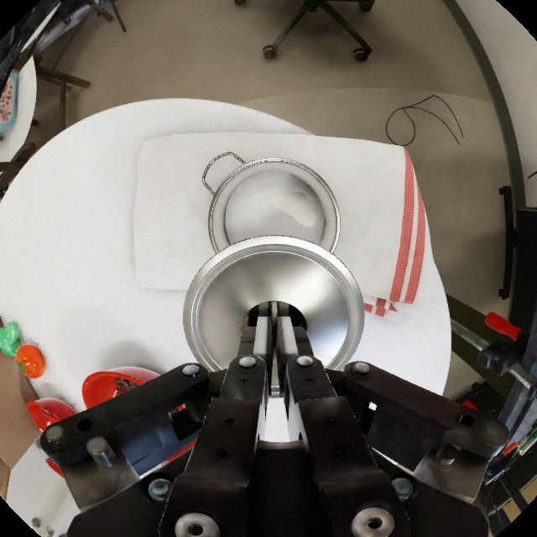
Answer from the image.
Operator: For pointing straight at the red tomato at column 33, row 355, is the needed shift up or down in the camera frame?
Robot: In the picture, down.
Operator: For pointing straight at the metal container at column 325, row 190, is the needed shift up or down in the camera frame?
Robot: In the picture, up.
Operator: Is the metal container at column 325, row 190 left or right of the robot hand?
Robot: Confirmed: right.
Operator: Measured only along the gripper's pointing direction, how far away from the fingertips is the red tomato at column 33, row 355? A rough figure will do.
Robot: Close to 3 inches.
